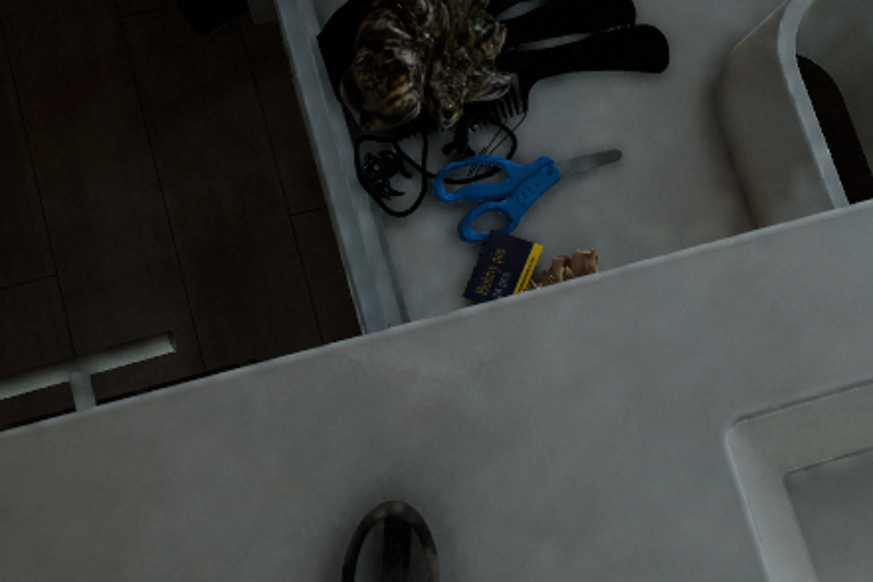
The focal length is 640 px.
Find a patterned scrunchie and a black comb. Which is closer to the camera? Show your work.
Patterned scrunchie: pixel (418, 28), depth ≈ 40.2 cm
Black comb: pixel (559, 14), depth ≈ 46.4 cm
Compare the depths: 40.2 < 46.4
Closer: patterned scrunchie
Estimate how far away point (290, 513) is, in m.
0.172
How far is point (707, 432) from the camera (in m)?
0.178
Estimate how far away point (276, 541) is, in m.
0.171
